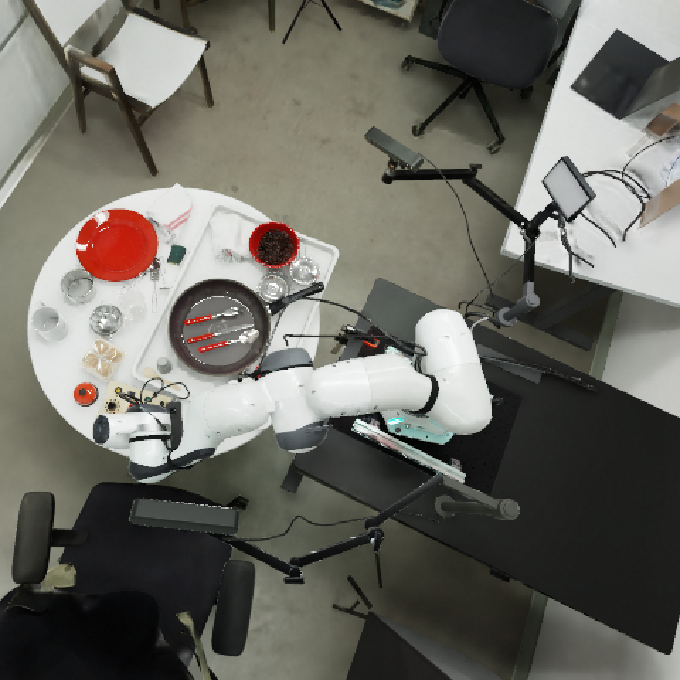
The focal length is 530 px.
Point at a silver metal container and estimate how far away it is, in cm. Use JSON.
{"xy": [74, 282], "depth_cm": 167.0}
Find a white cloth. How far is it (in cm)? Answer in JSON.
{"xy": [227, 242], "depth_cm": 167.4}
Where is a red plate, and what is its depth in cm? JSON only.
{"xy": [115, 257], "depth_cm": 170.2}
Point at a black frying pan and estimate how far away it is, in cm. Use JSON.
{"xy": [224, 291], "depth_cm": 168.1}
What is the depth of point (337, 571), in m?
2.17
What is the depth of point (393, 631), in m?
1.81
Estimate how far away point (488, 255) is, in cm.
263.4
